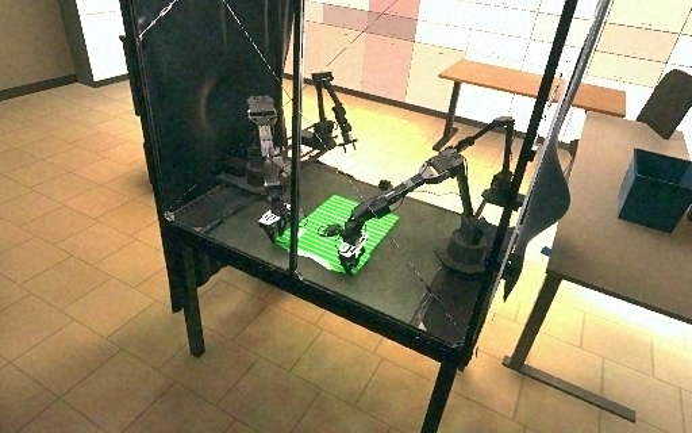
The scene depth at point x=625, y=355 is 2.36 meters.
Point x=334, y=425 and point x=523, y=294 differ in depth, and the closer of them is point x=334, y=425.
Going straight from the blue crate located at x=645, y=203 to point x=334, y=425 covers 1.69 meters.
Point x=185, y=353 sits 2.15 meters from the camera.
Measured from the camera, the closer of point x=404, y=368 and point x=188, y=99 is point x=188, y=99.
The scene depth at the blue crate located at x=645, y=203 is 2.01 meters.
The scene depth at point x=684, y=398 is 2.16 meters.
